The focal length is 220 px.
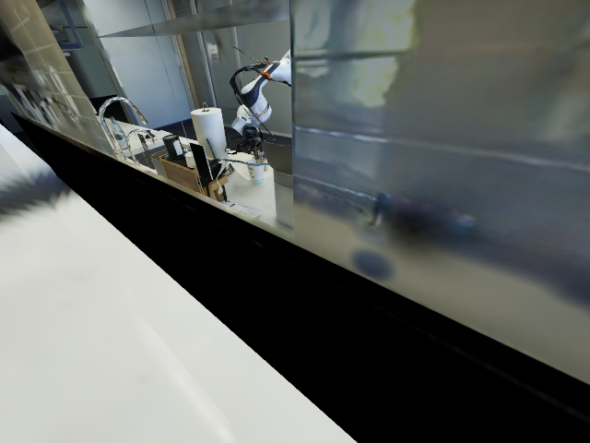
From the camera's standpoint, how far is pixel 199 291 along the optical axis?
133.2cm

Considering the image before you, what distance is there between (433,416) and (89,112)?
179.3cm

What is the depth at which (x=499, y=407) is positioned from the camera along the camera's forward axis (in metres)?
0.42

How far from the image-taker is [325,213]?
1.647 feet

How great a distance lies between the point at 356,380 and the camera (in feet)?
2.28

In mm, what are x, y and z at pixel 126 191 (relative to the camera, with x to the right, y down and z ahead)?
(-960, -168, 1148)

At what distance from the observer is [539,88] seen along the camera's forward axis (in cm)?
25.4

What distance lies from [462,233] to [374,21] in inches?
12.71

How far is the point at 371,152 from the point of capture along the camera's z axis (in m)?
0.38

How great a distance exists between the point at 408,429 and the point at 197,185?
103.2 centimetres

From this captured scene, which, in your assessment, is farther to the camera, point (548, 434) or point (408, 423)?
point (408, 423)

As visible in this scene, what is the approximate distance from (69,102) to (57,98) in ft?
0.75

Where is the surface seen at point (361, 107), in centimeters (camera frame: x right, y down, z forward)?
(9.8, -17.4, 35.0)

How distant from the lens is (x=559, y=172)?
11.00 inches

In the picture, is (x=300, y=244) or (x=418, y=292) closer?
(x=418, y=292)

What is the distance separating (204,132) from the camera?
101.5 cm

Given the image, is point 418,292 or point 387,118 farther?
point 418,292
